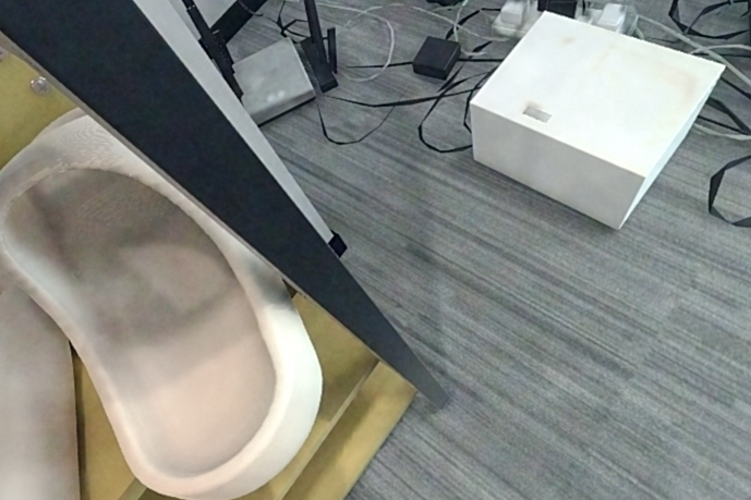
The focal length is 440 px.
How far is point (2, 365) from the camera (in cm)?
21.6
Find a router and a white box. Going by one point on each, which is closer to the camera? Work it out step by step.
Router: at (261, 84), depth ≈ 95.4 cm
White box: at (554, 134), depth ≈ 62.4 cm
Compare the depths: 62.4 < 95.4
Closer: white box
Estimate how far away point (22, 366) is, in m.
0.224
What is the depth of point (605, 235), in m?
0.702
